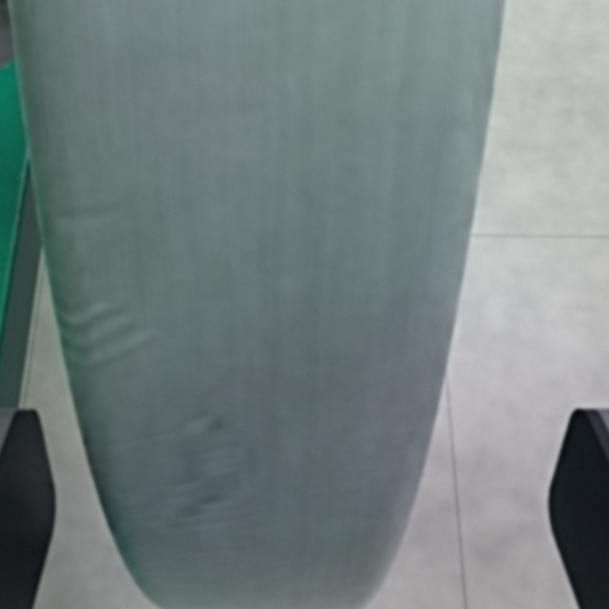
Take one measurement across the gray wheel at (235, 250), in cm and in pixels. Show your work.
True span ≈ 3.4 cm
Edges: (43, 250), (468, 250)
Apparent span = 468 - 43 = 425 px
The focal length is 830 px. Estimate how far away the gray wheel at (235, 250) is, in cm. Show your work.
Depth = focal length × true span / apparent span = 830 × 3.4 / 425 = 6.6 cm
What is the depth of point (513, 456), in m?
1.137
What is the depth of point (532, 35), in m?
1.450
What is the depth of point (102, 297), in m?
0.067
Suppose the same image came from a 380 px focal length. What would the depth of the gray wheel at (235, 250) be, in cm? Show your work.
Depth = focal length × true span / apparent span = 380 × 3.4 / 425 = 3.0 cm
